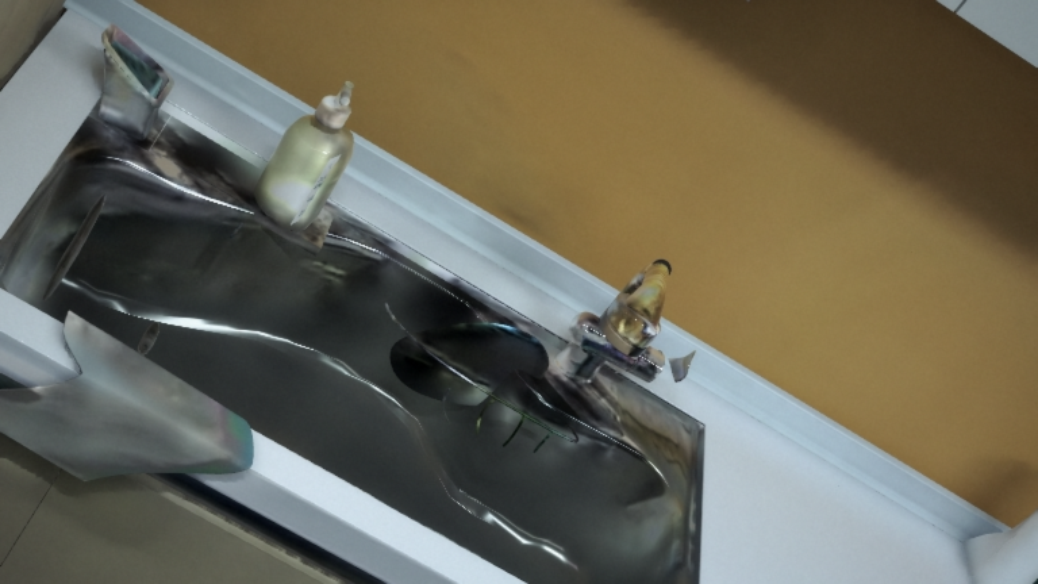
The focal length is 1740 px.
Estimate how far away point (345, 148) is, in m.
2.017
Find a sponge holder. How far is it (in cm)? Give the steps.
Position in the image: (123, 111)
Edges: (104, 120), (144, 51)
Apparent size = sqrt((144 - 104)**2 + (120 - 51)**2) = 80 px
Actual size ~ 9.5 cm
Distance from the camera = focal length * actual size / apparent size = 1740 * 9.5 / 80 = 206.6 cm
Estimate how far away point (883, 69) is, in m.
2.076
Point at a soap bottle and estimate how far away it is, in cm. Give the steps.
Position in the image: (319, 156)
Edges: (274, 221), (353, 83)
Apparent size = sqrt((353 - 274)**2 + (221 - 83)**2) = 159 px
Actual size ~ 19.5 cm
Distance from the camera = focal length * actual size / apparent size = 1740 * 19.5 / 159 = 213.4 cm
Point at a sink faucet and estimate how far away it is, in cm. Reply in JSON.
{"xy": [584, 354], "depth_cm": 215.5}
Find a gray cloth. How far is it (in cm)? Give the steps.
Position in the image: (116, 402)
Edges: (94, 479), (162, 367)
Apparent size = sqrt((162 - 94)**2 + (479 - 367)**2) = 131 px
Actual size ~ 12.9 cm
Distance from the camera = focal length * actual size / apparent size = 1740 * 12.9 / 131 = 171.3 cm
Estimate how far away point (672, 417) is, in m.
2.243
